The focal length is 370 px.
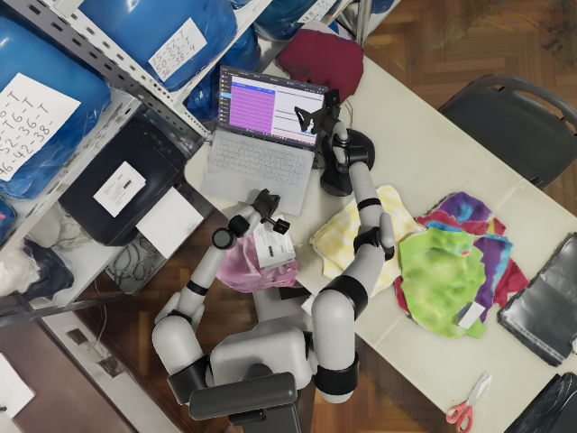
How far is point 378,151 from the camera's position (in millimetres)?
1246

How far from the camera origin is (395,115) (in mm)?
1247

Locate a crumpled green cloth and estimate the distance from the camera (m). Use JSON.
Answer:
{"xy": [444, 296], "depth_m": 1.149}

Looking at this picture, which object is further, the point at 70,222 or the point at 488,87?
the point at 70,222

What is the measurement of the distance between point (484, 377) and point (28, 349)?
1561mm

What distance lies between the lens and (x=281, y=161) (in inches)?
49.51

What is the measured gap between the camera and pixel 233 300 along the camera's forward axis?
78.21 inches

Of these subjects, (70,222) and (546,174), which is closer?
(546,174)

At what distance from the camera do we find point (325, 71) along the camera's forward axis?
49.36 inches

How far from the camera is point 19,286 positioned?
1.36 m

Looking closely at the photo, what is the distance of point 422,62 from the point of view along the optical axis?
1.96m

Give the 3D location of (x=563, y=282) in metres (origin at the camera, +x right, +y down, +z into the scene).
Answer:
(0.835, 0.202, 1.129)

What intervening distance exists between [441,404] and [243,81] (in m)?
1.20

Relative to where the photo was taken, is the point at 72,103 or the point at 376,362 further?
the point at 376,362

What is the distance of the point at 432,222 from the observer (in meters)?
1.16

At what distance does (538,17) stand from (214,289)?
219.8 cm

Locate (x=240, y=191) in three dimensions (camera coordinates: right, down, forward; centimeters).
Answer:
(-16.6, -8.5, 127.4)

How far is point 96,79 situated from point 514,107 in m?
1.15
